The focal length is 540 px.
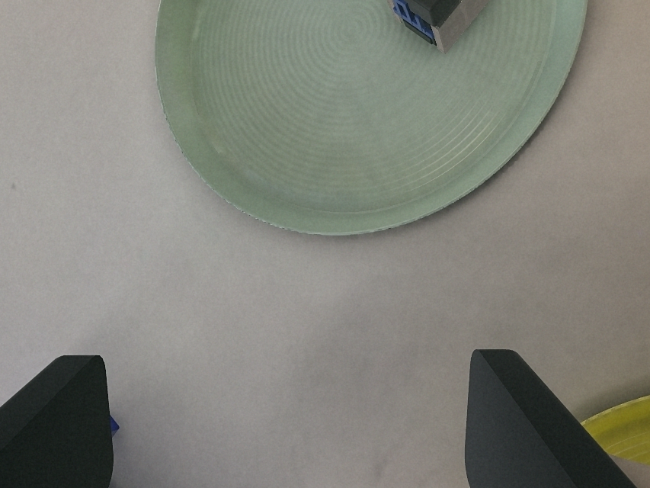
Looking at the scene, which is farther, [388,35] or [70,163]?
[70,163]

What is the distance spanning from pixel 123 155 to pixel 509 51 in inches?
7.67

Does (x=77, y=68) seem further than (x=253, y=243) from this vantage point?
Yes

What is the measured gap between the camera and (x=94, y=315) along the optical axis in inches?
11.06

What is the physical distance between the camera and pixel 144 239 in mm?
274

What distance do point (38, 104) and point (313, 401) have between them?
8.98 inches

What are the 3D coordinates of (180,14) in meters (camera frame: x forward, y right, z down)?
(0.264, -0.072, -0.114)

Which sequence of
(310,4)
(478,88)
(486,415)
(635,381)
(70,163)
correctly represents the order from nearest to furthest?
(486,415), (635,381), (478,88), (310,4), (70,163)

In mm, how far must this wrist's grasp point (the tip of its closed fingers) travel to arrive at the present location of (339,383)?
154

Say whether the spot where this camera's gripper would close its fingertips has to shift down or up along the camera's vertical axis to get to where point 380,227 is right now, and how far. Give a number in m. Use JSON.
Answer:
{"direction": "up", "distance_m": 0.031}

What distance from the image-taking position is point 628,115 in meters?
0.21

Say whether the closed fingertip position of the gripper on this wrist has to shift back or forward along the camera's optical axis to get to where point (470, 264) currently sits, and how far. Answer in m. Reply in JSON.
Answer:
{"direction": "forward", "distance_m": 0.135}

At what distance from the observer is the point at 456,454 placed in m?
0.22

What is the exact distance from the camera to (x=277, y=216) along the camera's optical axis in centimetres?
23.5

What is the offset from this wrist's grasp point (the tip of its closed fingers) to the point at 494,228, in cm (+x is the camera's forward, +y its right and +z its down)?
(13.3, 7.4, -3.1)

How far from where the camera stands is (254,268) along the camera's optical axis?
0.828 ft

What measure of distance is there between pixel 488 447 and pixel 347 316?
164 mm

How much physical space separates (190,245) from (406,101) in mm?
124

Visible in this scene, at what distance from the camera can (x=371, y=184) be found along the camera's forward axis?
0.766 ft

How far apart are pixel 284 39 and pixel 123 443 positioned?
0.21 metres

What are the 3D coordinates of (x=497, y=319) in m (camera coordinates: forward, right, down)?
(0.216, 0.069, 0.030)

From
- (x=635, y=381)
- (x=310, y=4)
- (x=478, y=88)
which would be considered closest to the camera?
(x=635, y=381)

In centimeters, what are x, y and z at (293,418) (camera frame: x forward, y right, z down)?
(24.1, -1.4, 7.8)

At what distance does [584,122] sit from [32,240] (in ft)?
0.93

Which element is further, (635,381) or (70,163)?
(70,163)

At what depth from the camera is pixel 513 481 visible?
6.3cm

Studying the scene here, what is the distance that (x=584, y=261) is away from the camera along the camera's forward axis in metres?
0.21
